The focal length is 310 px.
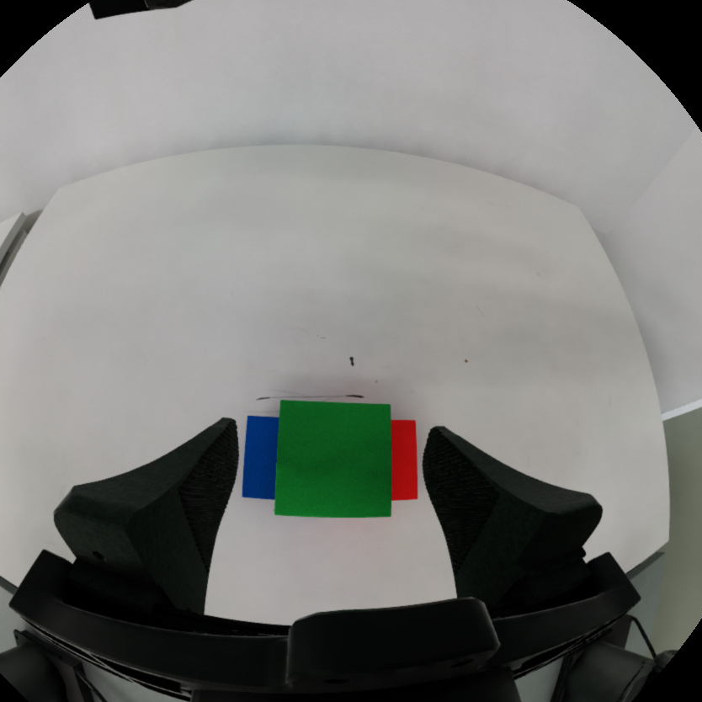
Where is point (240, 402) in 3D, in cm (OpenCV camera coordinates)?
(-8.5, 3.9, 22.2)

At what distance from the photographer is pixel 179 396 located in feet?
0.710

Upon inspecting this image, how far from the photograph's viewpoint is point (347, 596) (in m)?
0.172

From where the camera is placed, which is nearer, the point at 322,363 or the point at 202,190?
the point at 322,363

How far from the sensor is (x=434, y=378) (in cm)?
25.1

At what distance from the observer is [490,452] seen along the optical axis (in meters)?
0.230

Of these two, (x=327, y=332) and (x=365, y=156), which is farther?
(x=365, y=156)

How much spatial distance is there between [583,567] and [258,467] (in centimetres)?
16.0

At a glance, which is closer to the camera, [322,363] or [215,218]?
[322,363]

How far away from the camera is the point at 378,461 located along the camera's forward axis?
12.2cm

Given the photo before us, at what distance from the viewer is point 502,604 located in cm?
4.6

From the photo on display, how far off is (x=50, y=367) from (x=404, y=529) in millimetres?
368

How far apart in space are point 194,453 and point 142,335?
0.724 feet

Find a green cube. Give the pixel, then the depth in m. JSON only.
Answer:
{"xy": [327, 445], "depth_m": 0.122}

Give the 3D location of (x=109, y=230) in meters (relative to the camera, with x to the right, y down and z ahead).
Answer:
(-0.300, -0.162, 0.282)

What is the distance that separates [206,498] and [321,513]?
2.07 inches

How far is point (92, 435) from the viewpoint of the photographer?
18.9 cm

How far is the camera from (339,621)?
0.019 m
